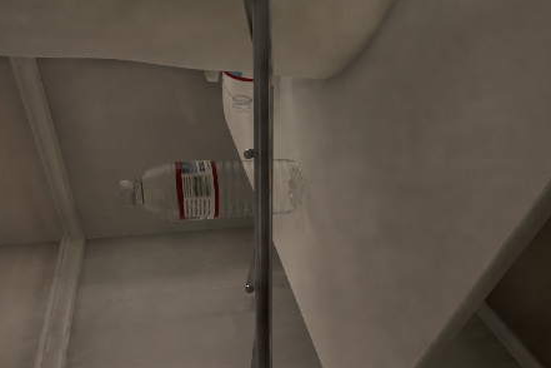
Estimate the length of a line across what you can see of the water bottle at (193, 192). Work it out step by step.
Real size: about 6.2 cm
Edges: (192, 161), (194, 220)
Size in the image = sqrt((194 - 192)^2 + (220 - 161)^2) = 59 px
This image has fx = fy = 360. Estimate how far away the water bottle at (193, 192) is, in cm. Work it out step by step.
Distance = focal length * real size / size in the image = 360 * 6.2 / 59 = 37.8 cm
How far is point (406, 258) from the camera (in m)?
0.242
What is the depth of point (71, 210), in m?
1.060
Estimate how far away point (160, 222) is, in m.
1.170
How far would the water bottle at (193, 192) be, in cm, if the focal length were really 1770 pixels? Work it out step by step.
Distance = focal length * real size / size in the image = 1770 * 6.2 / 59 = 186.0 cm
